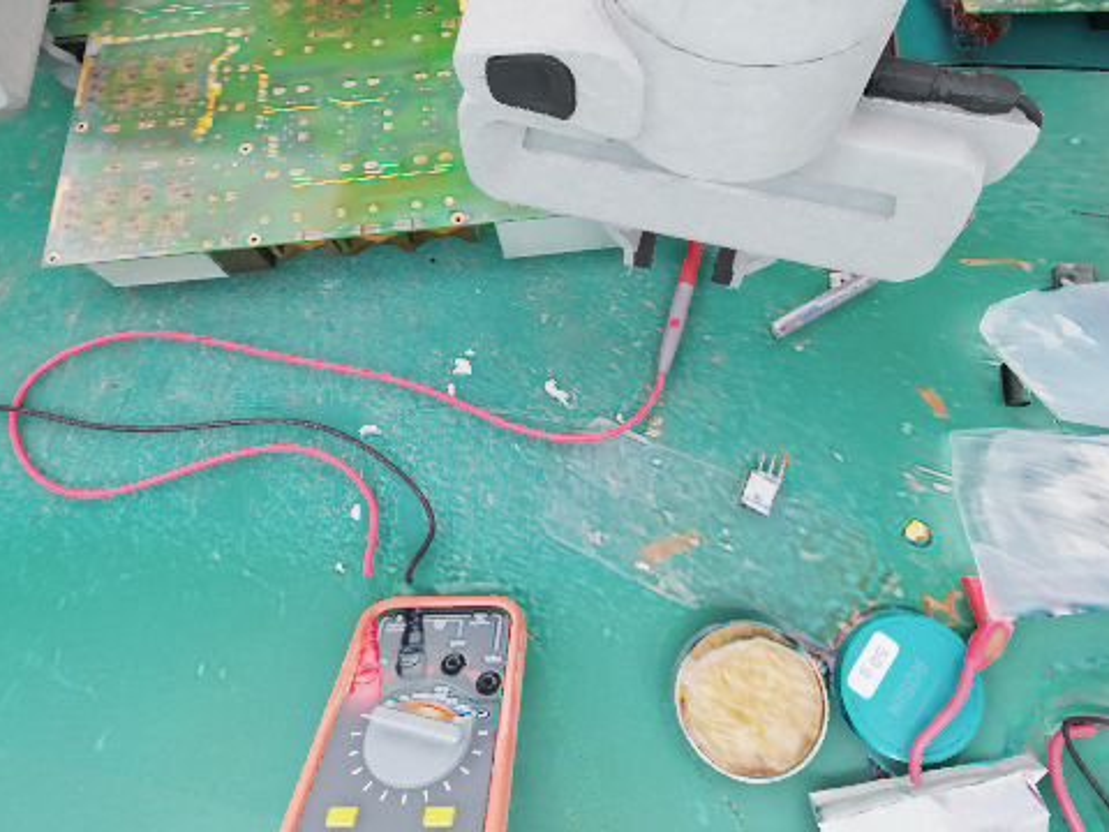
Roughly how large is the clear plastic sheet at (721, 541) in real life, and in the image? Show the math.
Physical size ≈ 15.9 cm
Opposite edges: (561, 476), (859, 598)
Size in pixels = √((859 − 561)² + (598 − 476)²) = 322 px
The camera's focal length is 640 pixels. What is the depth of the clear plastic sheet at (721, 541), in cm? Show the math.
Distance from the camera = focal length × physical size / size in pixels = 640 × 15.9 / 322 = 31.6 cm
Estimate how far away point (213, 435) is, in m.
0.354
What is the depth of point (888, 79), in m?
0.199
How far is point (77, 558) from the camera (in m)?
0.336
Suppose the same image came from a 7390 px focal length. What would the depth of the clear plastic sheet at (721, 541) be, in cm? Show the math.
Distance from the camera = focal length × physical size / size in pixels = 7390 × 15.9 / 322 = 364.9 cm
